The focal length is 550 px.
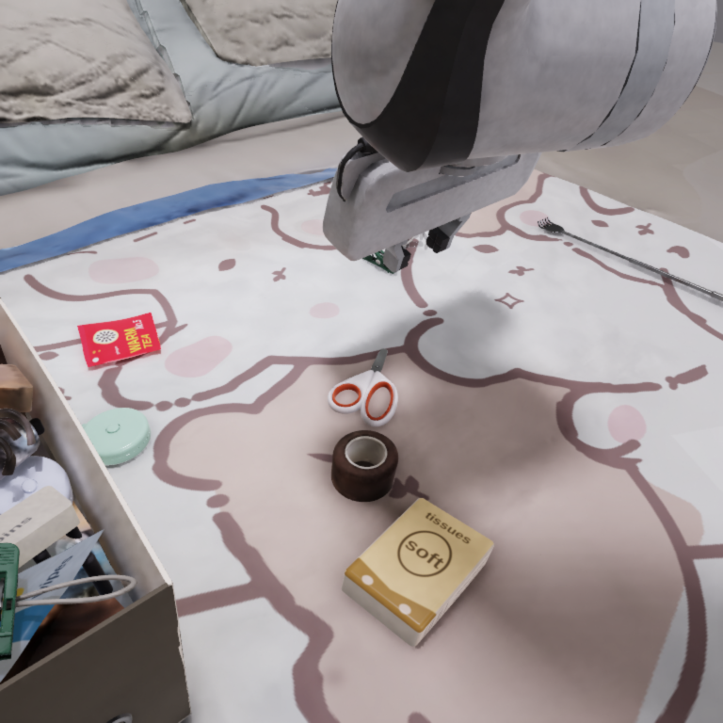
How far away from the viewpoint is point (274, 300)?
58.3 cm

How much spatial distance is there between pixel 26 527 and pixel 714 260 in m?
0.722

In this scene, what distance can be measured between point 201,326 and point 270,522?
0.815 feet

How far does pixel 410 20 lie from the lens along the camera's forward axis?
20.0 cm

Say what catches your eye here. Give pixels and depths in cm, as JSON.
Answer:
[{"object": "brown bandage roll", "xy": [352, 448], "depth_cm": 39.4}, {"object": "yellow pocket tissue pack", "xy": [392, 584], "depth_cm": 31.3}]

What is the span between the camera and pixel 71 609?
0.254 meters

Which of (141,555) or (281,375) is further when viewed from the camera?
(281,375)

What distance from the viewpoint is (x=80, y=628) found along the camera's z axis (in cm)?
24.7

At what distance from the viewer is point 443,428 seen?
0.435 m

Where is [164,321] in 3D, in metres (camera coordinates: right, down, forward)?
(-0.198, -0.040, 0.547)

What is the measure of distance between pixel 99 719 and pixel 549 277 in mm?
561

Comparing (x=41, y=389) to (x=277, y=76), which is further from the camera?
(x=277, y=76)

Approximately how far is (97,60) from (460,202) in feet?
2.333

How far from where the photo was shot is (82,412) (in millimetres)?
451

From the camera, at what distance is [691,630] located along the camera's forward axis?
31.8 centimetres

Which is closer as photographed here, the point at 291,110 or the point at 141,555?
the point at 141,555

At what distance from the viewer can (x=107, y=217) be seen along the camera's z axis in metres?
0.654

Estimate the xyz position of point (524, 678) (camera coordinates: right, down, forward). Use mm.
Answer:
(88, 171, 296)
